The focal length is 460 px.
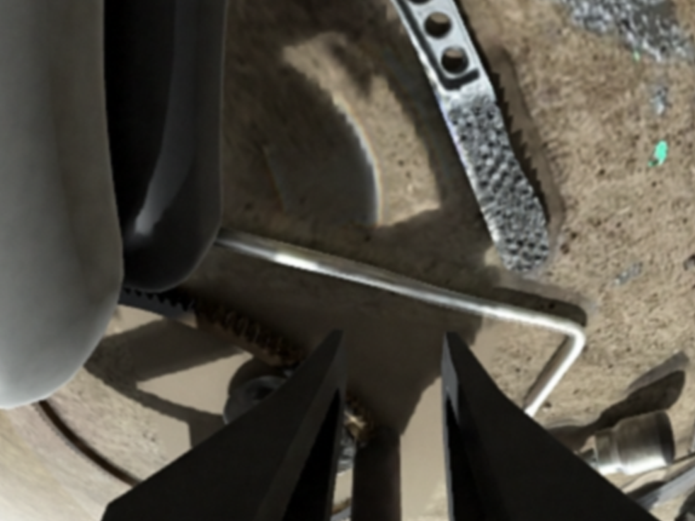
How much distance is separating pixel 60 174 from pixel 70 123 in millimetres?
12

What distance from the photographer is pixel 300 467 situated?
73 mm

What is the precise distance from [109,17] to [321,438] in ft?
0.427

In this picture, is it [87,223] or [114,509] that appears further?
[87,223]

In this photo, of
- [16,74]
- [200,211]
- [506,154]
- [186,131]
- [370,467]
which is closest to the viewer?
[16,74]

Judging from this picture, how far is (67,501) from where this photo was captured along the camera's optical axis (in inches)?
28.83

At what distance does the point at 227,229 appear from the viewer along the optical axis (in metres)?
0.285

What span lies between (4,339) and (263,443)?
7.5 cm

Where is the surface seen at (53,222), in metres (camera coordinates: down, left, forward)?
(-0.007, 0.070, 0.095)

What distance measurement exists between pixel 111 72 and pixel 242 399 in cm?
29.4

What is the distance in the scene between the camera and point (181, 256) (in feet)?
0.569

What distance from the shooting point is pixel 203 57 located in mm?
146

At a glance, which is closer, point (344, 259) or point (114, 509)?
point (114, 509)

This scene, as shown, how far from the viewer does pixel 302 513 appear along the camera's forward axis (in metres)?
0.093

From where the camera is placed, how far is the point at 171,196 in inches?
6.19

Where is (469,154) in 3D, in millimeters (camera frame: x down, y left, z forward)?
(-57, -65, 238)

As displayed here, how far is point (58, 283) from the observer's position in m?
0.101
